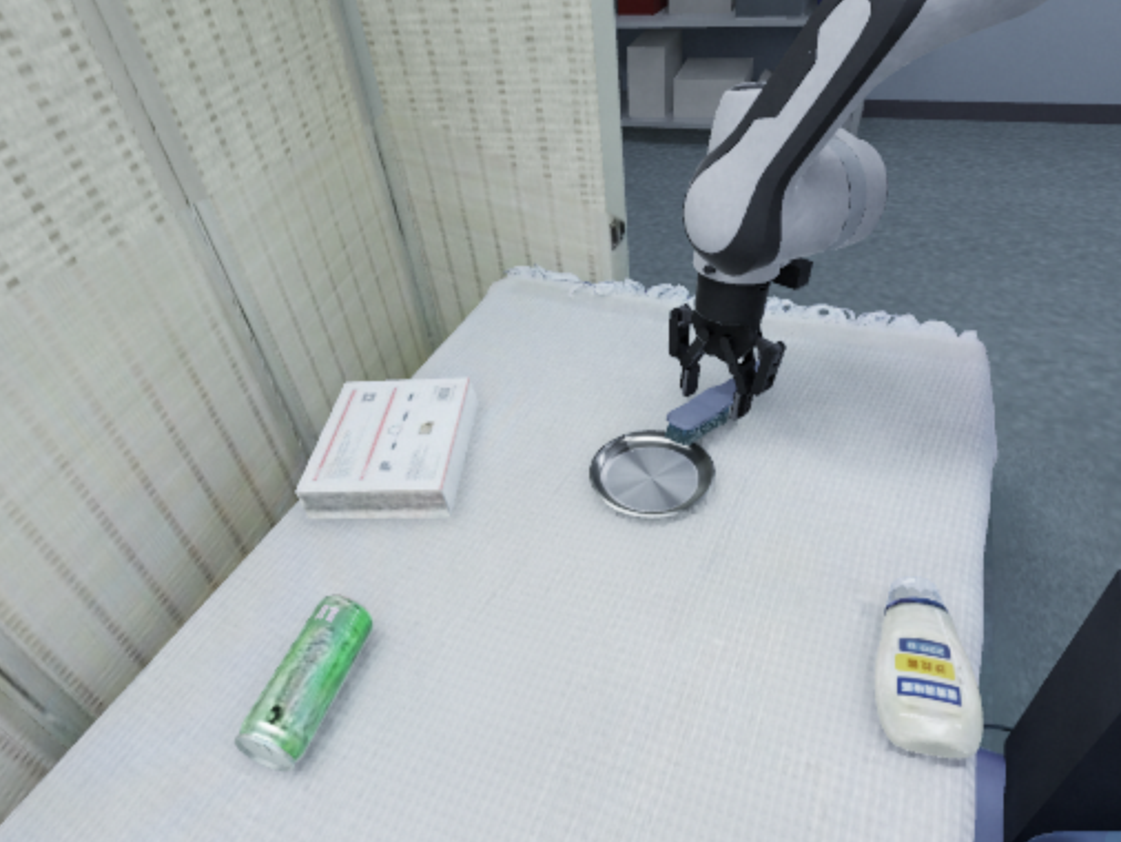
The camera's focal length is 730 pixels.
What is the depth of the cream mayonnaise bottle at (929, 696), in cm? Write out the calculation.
Real size ≈ 12.2 cm
Opposite edges: (929, 604), (929, 755)
Size in pixels = 755 - 604 = 151 px
Depth = focal length × real size / size in pixels = 730 × 12.2 / 151 = 59.0 cm
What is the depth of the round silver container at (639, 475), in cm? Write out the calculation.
Real size ≈ 14.1 cm
Opposite edges: (589, 474), (715, 474)
Size in pixels = 715 - 589 = 126 px
Depth = focal length × real size / size in pixels = 730 × 14.1 / 126 = 81.7 cm
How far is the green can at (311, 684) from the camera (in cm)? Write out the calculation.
Real size ≈ 5.5 cm
Opposite edges: (279, 665), (334, 698)
Size in pixels = √((334 - 279)² + (698 - 665)²) = 64 px
Depth = focal length × real size / size in pixels = 730 × 5.5 / 64 = 62.7 cm
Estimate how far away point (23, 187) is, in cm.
67.6
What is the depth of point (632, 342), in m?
1.04
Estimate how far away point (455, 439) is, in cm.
85.0
